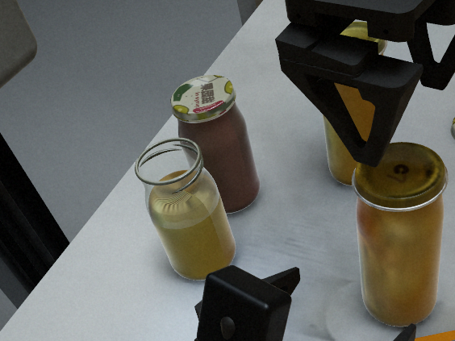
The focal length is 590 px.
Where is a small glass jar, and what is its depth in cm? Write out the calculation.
Location: (180, 171)
Opposite edges: (152, 222), (220, 194)
Size in the image = √((220 - 152)² + (222 - 194)²) = 74 px
True size ≈ 6.1 cm
Depth = focal length · true size / size in the image = 590 · 6.1 / 74 = 48.6 cm
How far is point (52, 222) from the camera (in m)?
0.858
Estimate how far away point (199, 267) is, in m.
0.516
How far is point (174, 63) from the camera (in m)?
2.238
